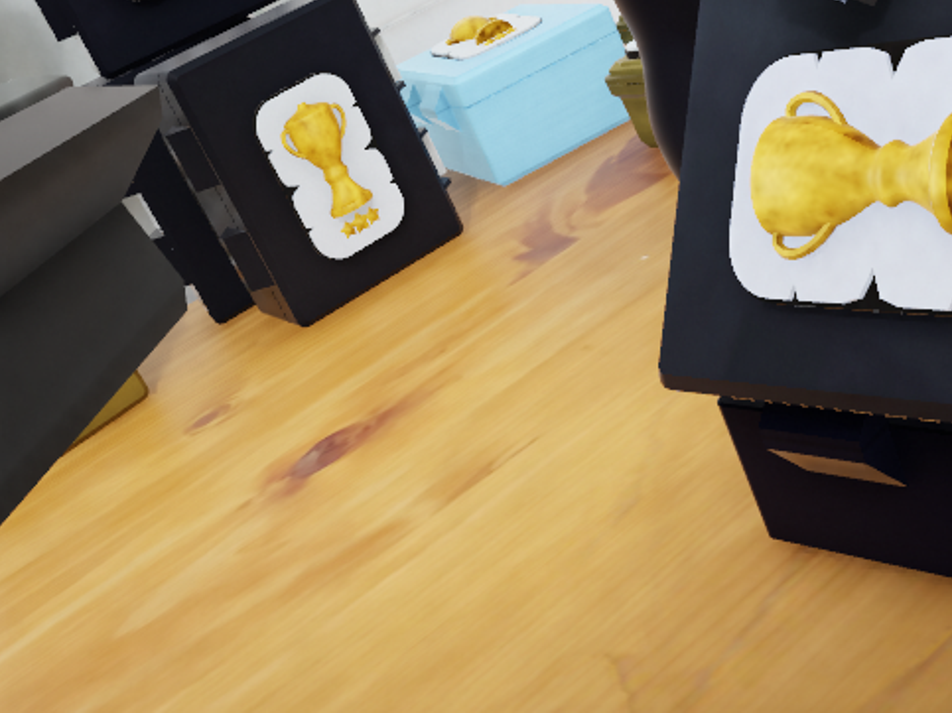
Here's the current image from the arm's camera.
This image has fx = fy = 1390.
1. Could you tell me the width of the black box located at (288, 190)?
0.100 m or so.
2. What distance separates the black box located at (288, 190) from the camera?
The camera is 0.580 m from the black box located at (288, 190).
